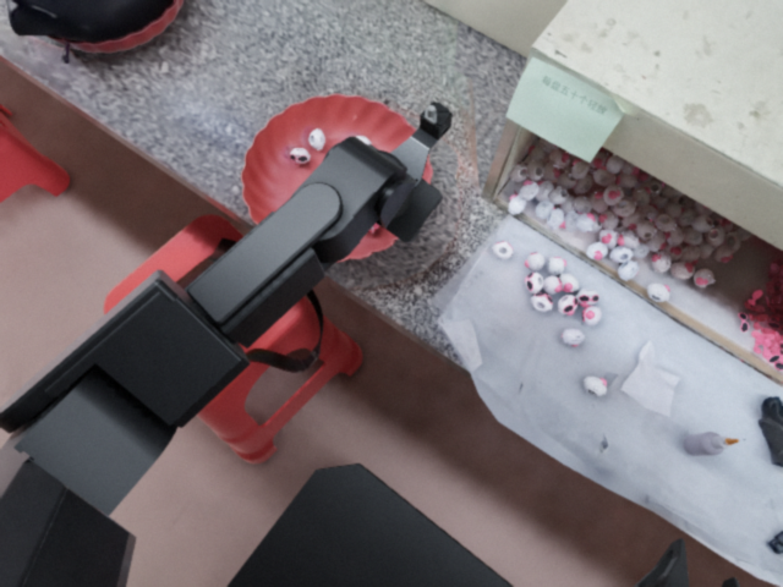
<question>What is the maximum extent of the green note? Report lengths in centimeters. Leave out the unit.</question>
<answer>9.9</answer>
